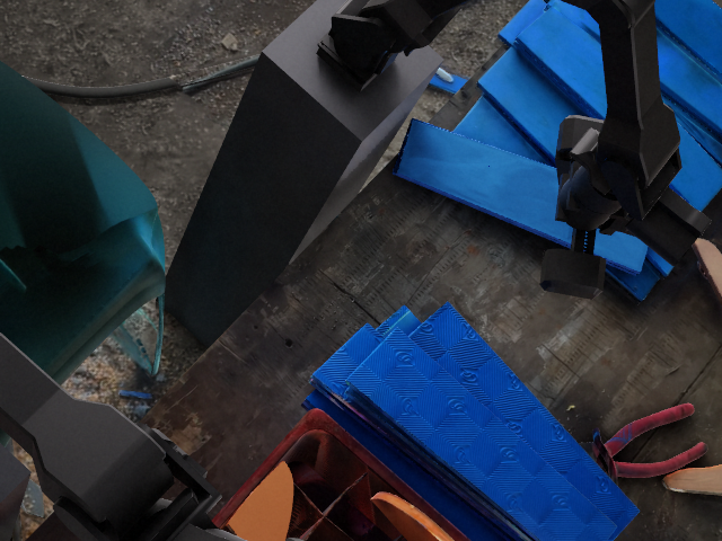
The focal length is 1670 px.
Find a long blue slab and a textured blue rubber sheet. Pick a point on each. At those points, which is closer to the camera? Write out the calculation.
Long blue slab: at (485, 176), depth ≈ 185.1 cm
Textured blue rubber sheet: at (465, 420), depth ≈ 162.1 cm
Compare the depths: 162.1 < 185.1
Closer to the camera: textured blue rubber sheet
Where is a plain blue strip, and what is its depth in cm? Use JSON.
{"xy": [530, 96], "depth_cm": 190.2}
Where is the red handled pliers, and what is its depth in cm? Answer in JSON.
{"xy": [630, 432], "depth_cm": 180.5}
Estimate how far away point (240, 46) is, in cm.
261.0
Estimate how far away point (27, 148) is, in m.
1.916
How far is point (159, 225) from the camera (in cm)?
198.9
